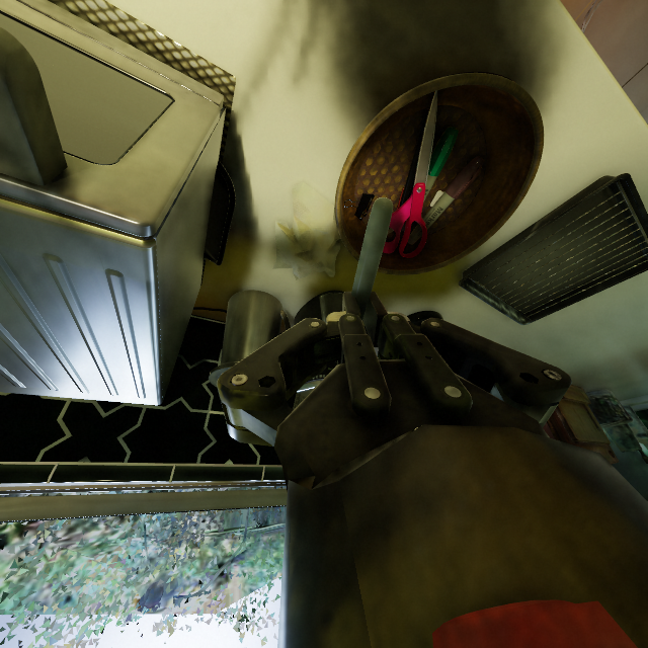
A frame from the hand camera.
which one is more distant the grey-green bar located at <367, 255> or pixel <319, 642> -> The farther one is the grey-green bar located at <367, 255>.
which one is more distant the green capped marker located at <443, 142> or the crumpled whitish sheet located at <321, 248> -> The farther one is the crumpled whitish sheet.
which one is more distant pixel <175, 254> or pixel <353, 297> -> The farther one is pixel <175, 254>.
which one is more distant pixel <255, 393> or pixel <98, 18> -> The farther one is pixel <98, 18>.
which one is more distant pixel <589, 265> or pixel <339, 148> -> The farther one is pixel <589, 265>.
